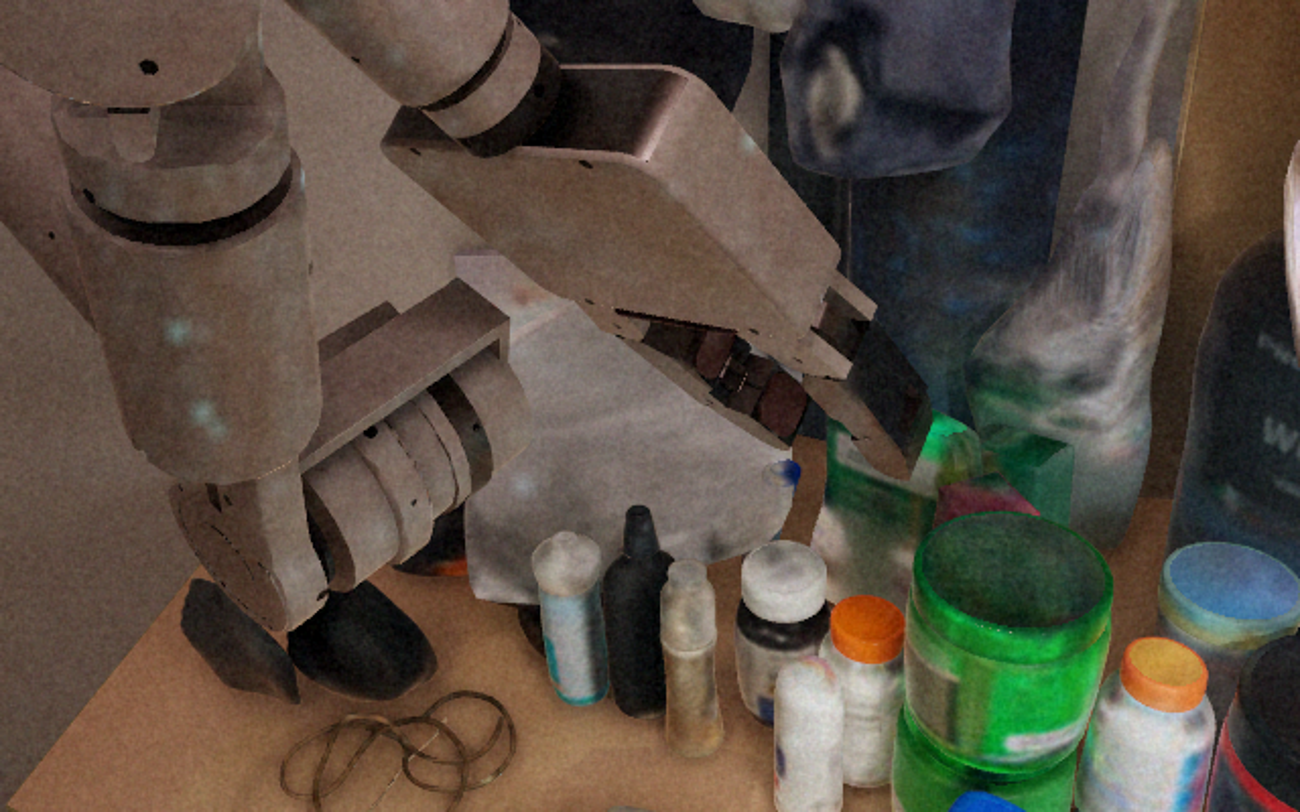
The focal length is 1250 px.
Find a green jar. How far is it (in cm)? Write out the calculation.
Location: (1016, 593)
Edge pixels: (1000, 773), (1014, 511)
Apparent span = √((1014 - 1000)² + (773 - 511)²) = 262 px
Real span ≈ 12.7 cm
Distance = focal length · real span / apparent span = 1250 · 12.7 / 262 = 60.6 cm
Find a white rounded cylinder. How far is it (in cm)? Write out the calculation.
Location: (799, 766)
Edge pixels: (774, 733), (842, 733)
Apparent span = 842 - 774 = 68 px
Real span ≈ 3.6 cm
Distance = focal length · real span / apparent span = 1250 · 3.6 / 68 = 66.2 cm
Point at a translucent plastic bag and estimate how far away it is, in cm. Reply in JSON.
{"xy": [1079, 344], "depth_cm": 77.1}
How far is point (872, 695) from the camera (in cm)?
67.3
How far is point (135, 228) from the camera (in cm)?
37.5
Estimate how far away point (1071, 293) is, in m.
0.789
